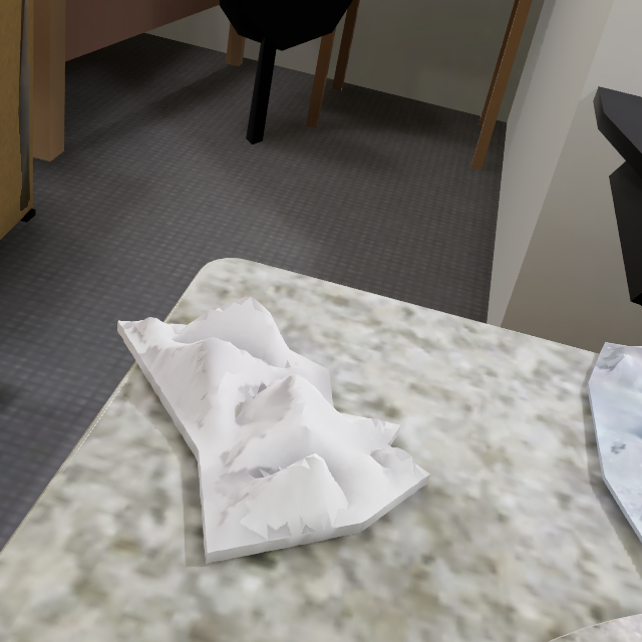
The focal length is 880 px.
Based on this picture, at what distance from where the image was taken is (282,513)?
0.29 meters

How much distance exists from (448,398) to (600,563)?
0.10 metres

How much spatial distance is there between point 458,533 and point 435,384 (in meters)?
0.09

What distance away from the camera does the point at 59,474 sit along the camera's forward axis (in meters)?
0.30

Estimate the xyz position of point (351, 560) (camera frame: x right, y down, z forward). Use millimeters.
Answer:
(10, 80, 294)

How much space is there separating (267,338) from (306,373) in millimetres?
21

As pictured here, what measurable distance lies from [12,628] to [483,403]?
8.33 inches

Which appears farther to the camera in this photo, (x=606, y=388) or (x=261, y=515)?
(x=606, y=388)

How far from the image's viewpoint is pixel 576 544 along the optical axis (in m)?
0.32

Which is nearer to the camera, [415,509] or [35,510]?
[35,510]

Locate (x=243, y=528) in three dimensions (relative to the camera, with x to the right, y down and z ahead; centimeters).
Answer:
(-2.5, 6.7, 28.5)

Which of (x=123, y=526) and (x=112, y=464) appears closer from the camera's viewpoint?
(x=123, y=526)

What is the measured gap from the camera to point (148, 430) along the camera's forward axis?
0.33 meters

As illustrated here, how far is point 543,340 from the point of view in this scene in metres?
0.43

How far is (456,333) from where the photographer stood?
426 mm

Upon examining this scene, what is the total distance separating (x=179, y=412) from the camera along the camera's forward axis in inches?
12.99

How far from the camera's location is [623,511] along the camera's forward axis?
13.11 inches
